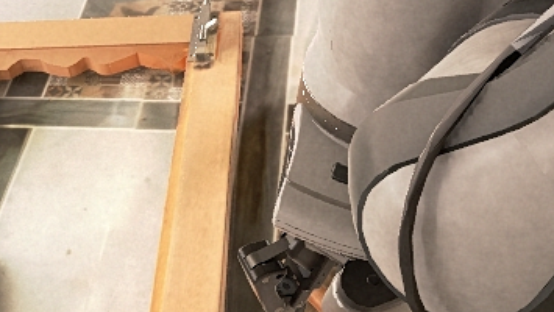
1. camera to the spot at [55, 200] distance pls
1. 1123 millimeters
2. 527 millimeters
3. 362 millimeters
4. 770 millimeters
4.
2. Of the spot at [208, 69] and the spot at [422, 85], is the latter farther from the camera?
1. Yes
2. No
2.
3. Find the depth of the spot at [66, 0].
1. 283 millimeters
2. 539 millimeters
3. 149 millimeters
4. 1026 millimeters
4.
4. Between the spot at [55, 200] and the spot at [66, 0], how far is it?
1. 199 millimeters
2. 105 millimeters
3. 377 millimeters
4. 714 millimeters
3.
5. What's the camera's distance to the spot at [52, 124]?
1. 598 millimeters
2. 852 millimeters
3. 1215 millimeters
4. 420 millimeters
2.
6. Tell me the distance between the camera and the spot at [38, 309].
1. 675 millimeters
2. 161 millimeters
3. 330 millimeters
1.
7. From where this photo was taken, how far away is the spot at [142, 206]?
1. 760 millimeters
2. 449 millimeters
1.
